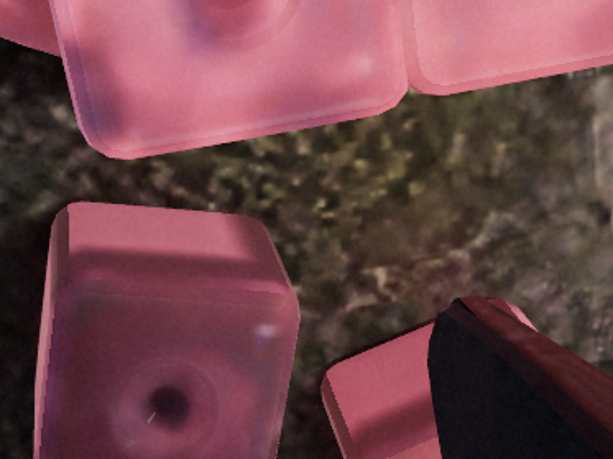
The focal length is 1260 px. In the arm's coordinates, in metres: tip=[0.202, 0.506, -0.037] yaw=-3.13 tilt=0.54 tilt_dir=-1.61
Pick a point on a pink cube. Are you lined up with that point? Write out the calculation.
Pink cube: pixel (168, 407)
Spot straight below the gripper: (93, 130)
Error right in the image: about 0.018 m
Error up in the image: about -0.081 m
Image right, in the arm's axes = (cos(yaw), sin(yaw)) = (cos(-3.13), sin(-3.13)) = (-1.000, -0.012)
Image up, in the arm's axes = (-sin(yaw), cos(yaw)) = (0.012, -1.000)
Move = error right * image right + error up * image up = 0.018 * (-1.000, -0.012) + (-0.081) * (0.012, -1.000) = (-0.019, 0.081) m
New position = tip + move = (0.202, 0.506) + (-0.019, 0.081) = (0.183, 0.587) m
Distance to move = sqrt((-0.019)^2 + 0.081^2) = 0.083 m
Lined up (within 0.02 m)? 0.083 >= 0.02, so no
